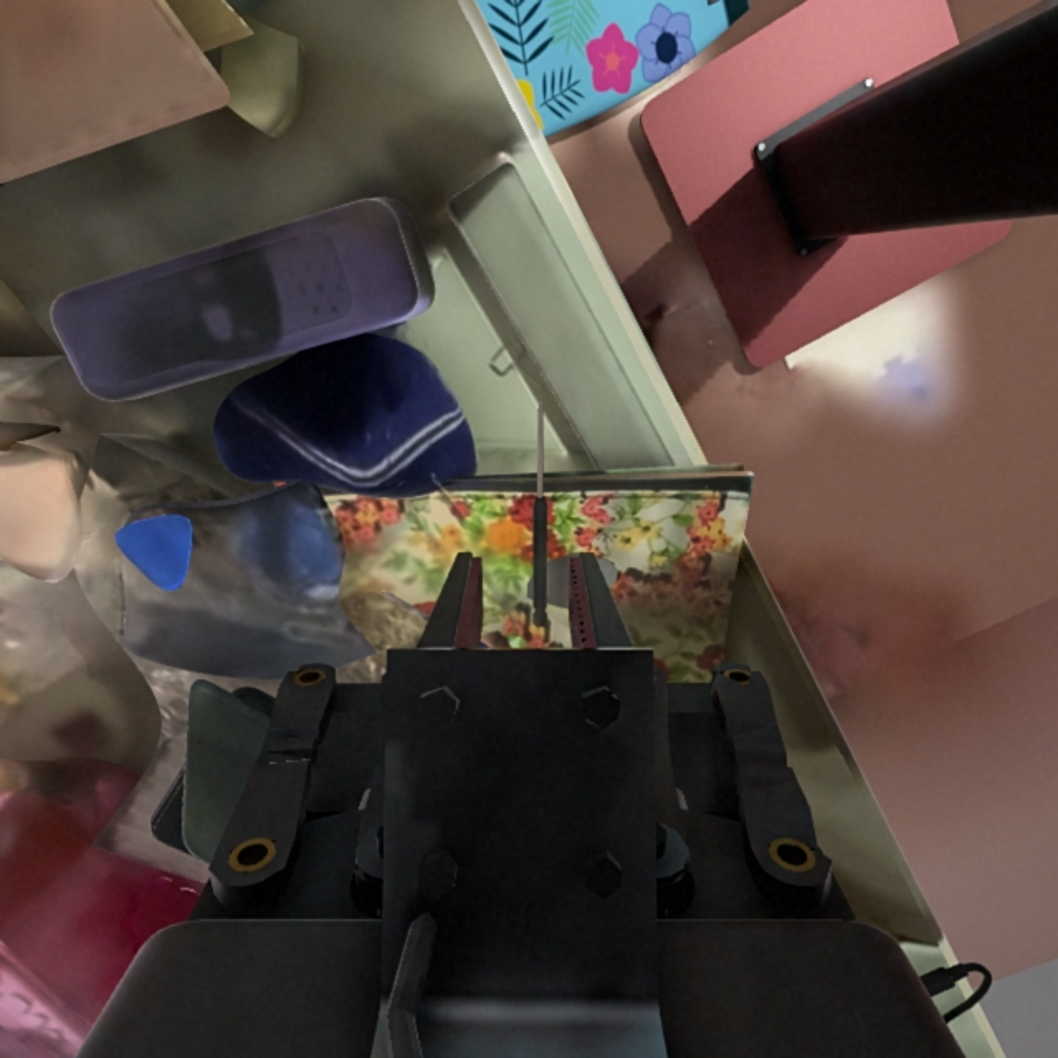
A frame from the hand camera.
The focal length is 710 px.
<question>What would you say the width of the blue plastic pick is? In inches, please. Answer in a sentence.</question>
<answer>The estimated width of the blue plastic pick is 1 inch.</answer>
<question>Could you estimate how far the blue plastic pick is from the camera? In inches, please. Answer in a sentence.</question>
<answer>Along the camera's viewing axis, the blue plastic pick is 9 inches out.</answer>
